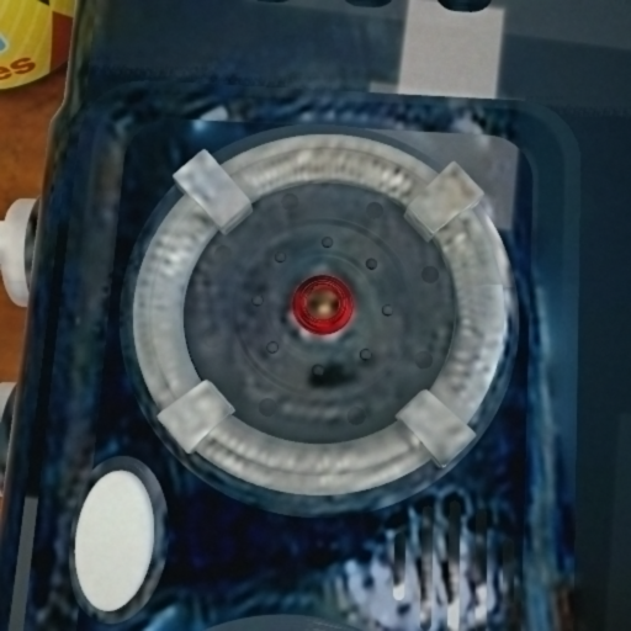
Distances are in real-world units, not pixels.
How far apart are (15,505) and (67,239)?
0.060m

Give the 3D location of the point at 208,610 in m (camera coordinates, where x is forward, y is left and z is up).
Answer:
(0.157, 0.023, -0.063)

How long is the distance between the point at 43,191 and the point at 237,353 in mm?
60

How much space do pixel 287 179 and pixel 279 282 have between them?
24 millimetres

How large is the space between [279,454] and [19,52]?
13.5 cm

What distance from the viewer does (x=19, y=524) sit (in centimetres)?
15.7

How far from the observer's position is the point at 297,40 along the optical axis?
177 millimetres

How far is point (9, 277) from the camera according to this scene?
0.182 meters

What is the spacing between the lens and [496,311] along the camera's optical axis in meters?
0.161

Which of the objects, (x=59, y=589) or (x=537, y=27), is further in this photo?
(x=537, y=27)

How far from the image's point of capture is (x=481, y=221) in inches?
6.73

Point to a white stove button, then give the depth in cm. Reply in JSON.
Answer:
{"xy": [127, 531], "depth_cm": 15.6}

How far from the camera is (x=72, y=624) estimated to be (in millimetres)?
156

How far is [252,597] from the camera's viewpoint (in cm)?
15.8

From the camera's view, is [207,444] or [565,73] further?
[565,73]

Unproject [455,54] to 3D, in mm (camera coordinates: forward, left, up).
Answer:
(177, -34, 63)

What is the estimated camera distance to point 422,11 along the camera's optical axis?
0.586 ft
